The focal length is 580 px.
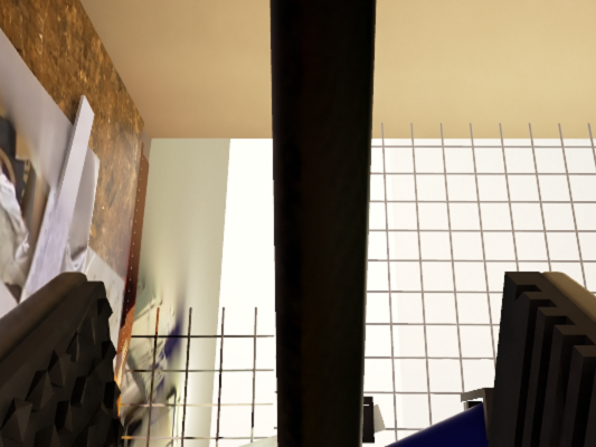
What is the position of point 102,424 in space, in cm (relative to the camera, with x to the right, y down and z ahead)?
(-2.2, 2.3, 6.6)

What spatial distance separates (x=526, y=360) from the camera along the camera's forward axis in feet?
0.201

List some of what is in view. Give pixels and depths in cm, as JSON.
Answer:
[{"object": "long white board", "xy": [67, 182], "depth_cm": 55.3}]

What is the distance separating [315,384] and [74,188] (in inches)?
21.90

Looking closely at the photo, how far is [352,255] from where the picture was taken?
2.21 inches

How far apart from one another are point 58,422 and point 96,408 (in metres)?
0.010

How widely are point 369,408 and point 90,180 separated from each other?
481mm

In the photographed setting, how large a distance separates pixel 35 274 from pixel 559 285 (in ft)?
1.672

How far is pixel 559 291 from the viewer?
6.1cm

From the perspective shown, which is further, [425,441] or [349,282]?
[425,441]

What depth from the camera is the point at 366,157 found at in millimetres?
54

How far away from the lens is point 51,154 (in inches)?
20.87

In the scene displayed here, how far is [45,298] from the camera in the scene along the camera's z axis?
0.199ft

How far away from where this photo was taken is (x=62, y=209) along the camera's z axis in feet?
1.778

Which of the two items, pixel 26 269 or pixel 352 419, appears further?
pixel 26 269

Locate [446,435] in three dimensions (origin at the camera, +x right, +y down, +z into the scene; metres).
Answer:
(0.186, 0.265, 0.727)

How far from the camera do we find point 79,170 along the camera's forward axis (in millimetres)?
582

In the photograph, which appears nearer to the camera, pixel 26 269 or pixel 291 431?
pixel 291 431
